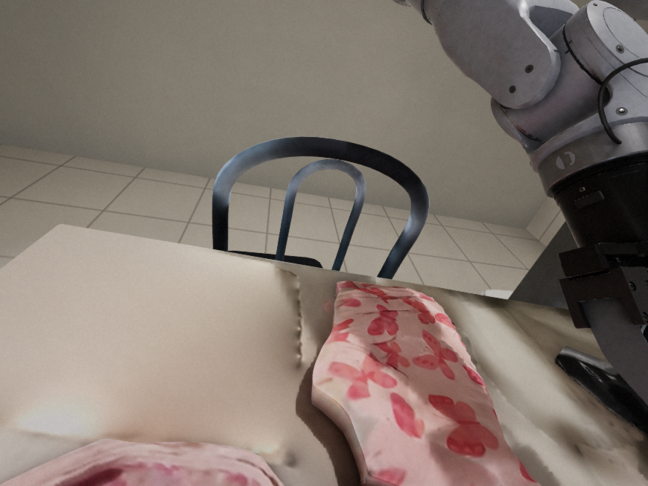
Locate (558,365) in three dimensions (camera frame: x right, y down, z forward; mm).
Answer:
(317, 165, 460)

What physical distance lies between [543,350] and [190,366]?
0.47m

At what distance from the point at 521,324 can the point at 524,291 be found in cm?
21.3

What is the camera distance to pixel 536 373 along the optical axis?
17.25 inches

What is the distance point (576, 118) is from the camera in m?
0.28

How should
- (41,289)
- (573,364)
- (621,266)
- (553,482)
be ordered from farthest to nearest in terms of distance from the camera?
(573,364)
(41,289)
(553,482)
(621,266)

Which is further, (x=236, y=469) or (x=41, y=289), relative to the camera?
(x=41, y=289)

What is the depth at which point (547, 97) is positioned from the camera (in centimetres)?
26.8

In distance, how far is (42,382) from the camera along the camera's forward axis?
0.28 metres

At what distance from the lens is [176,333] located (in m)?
0.35

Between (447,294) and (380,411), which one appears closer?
(380,411)

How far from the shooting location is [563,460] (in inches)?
13.69

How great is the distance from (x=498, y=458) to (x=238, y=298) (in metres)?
0.31

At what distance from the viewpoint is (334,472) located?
28.3 centimetres

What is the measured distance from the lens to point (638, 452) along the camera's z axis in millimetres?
379

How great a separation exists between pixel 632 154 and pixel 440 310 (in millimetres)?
279

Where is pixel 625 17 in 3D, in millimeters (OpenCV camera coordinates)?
(230, -174, 250)
